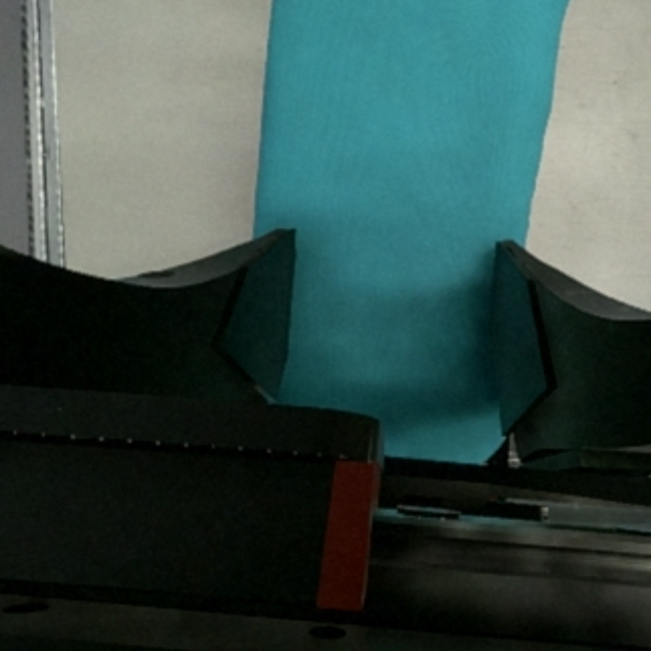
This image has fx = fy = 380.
<question>Is the surface at [415, 571] in front of the surface at [275, 49], as seen from the camera? Answer yes or no.</question>
<answer>Yes.</answer>
<question>From the camera's viewpoint, is the surface at [300, 389] closer in than the surface at [63, 1]? Answer yes or no.</question>
<answer>Yes.</answer>
<question>Give me the depth of the surface at [219, 328]. In cm, please.</question>
<answer>Around 9.1 centimetres.</answer>
